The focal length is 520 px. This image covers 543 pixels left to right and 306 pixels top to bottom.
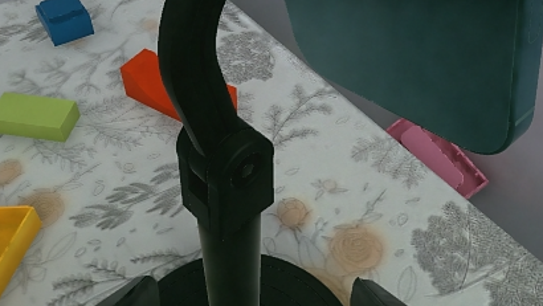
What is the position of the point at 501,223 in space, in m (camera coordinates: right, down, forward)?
(0.141, 0.043, 0.331)

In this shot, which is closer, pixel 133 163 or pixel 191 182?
pixel 191 182

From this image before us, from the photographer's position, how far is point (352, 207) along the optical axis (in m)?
0.295

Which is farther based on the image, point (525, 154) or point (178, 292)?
point (525, 154)

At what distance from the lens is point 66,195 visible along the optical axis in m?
0.295

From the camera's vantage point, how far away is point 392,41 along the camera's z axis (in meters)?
0.123

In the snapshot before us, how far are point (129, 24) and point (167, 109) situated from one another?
0.114m

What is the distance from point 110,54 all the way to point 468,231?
270 mm

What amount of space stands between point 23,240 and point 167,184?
8.3 cm

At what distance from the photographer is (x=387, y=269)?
0.882 ft

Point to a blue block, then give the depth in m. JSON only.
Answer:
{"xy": [73, 16], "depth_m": 0.385}

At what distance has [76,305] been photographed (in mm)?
250

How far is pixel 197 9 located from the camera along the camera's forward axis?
0.087 m

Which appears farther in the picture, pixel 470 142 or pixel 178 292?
pixel 178 292

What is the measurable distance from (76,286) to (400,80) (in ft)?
0.657

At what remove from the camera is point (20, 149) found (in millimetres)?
319

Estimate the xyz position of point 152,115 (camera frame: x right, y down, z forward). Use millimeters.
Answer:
(-78, -24, 341)

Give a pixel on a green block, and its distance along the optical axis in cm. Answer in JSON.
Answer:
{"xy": [57, 114], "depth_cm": 32.1}

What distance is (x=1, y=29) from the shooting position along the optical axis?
40.4 cm
